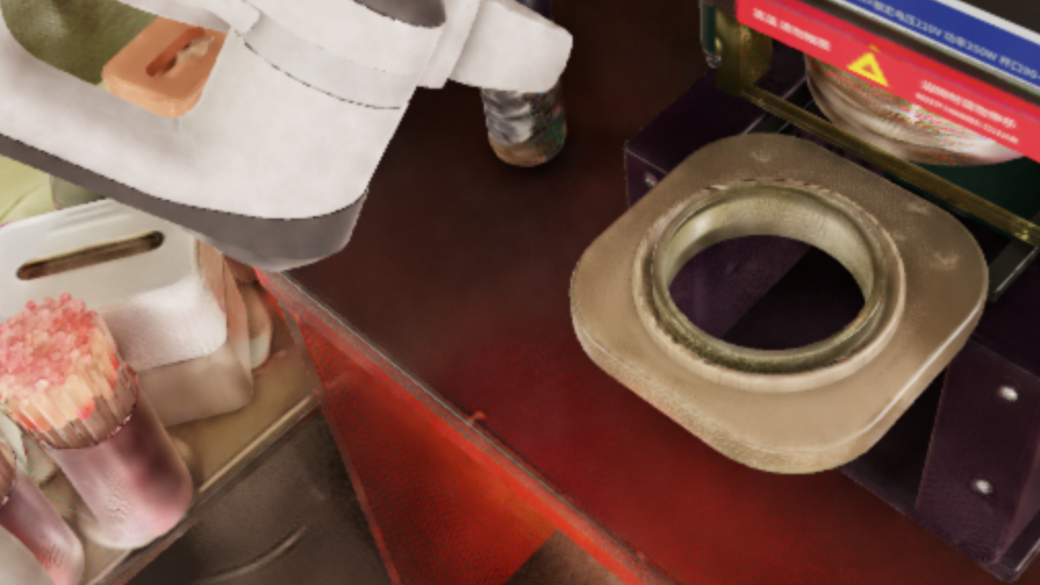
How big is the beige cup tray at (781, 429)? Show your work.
Actual size: about 15.7 cm
Edges: (661, 179), (922, 391)
Size in the image = sqrt((922 - 661)^2 + (391 - 179)^2) = 336 px
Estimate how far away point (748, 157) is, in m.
0.636
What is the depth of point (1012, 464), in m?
0.593
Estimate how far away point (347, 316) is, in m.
0.856
